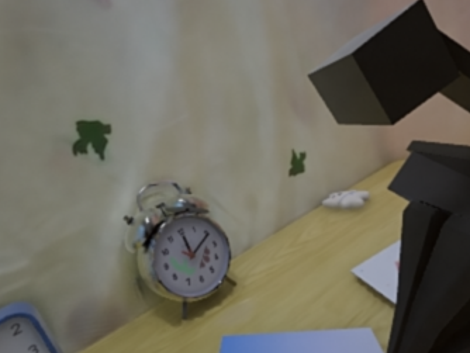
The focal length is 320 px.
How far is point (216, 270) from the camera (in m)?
0.390
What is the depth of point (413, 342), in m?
0.135
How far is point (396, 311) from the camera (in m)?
0.143
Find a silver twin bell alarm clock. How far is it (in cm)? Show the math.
Location: (192, 248)
Endpoints: (145, 185), (206, 296)
Size in the image = √((206 - 145)² + (296 - 185)²) = 127 px
Actual size ≈ 15.2 cm
Depth = focal length · actual size / size in the image = 320 · 15.2 / 127 = 38.3 cm
